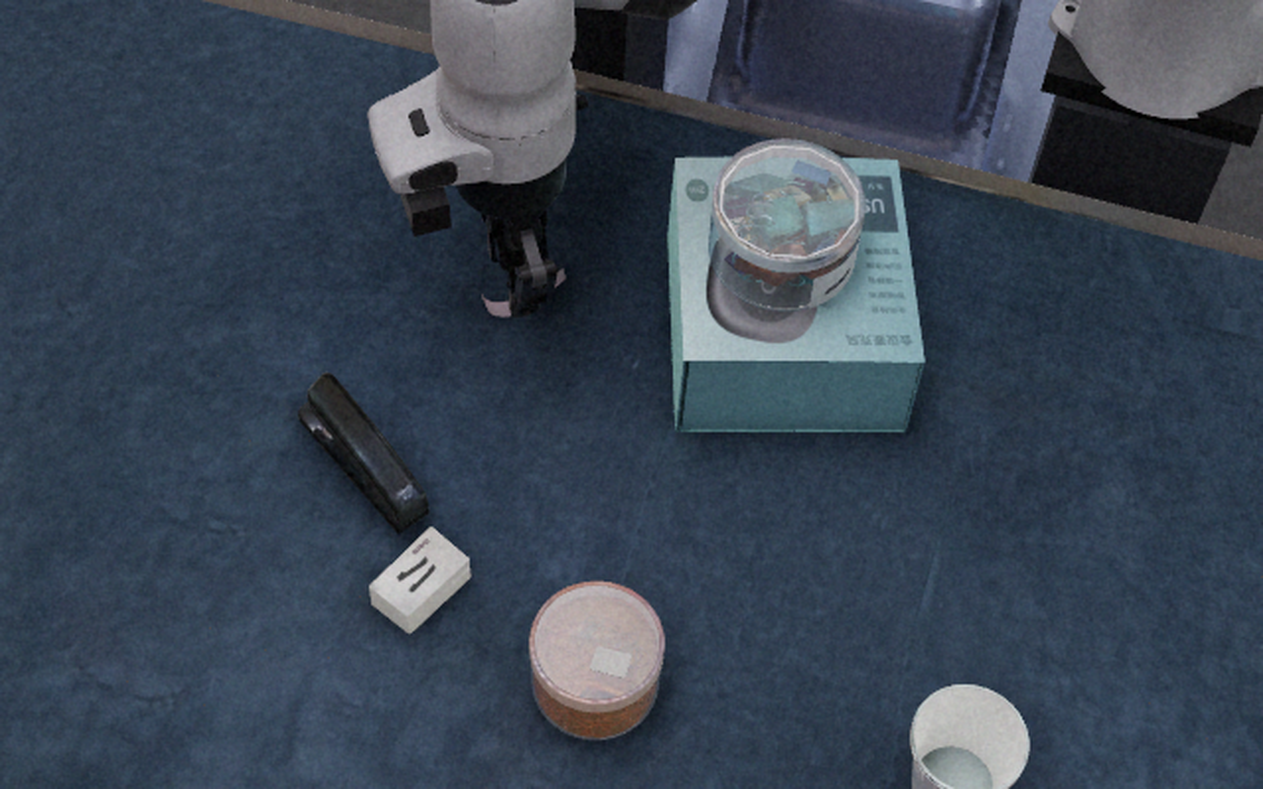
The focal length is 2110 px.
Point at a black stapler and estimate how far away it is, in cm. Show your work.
Position in the image: (328, 427)
Edge pixels: (308, 388), (420, 519)
Size in the image = √((420 - 308)² + (519 - 388)²) = 172 px
Real size ≈ 11.9 cm
Distance = focal length · real size / size in the image = 2110 · 11.9 / 172 = 146.0 cm
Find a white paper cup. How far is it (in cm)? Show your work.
Position in the image: (954, 720)
Edge pixels: (910, 736), (1028, 736)
Size in the image = 1028 - 910 = 118 px
Real size ≈ 7.3 cm
Distance = focal length · real size / size in the image = 2110 · 7.3 / 118 = 130.5 cm
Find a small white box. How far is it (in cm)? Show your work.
Position in the image: (411, 586)
Edge pixels: (386, 615), (455, 546)
Size in the image = √((455 - 386)² + (615 - 546)²) = 98 px
Real size ≈ 6.5 cm
Distance = focal length · real size / size in the image = 2110 · 6.5 / 98 = 139.9 cm
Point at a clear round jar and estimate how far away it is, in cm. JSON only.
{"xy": [762, 285], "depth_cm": 142.9}
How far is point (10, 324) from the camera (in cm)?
154.1
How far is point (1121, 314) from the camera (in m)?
1.579
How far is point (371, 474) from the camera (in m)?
1.435
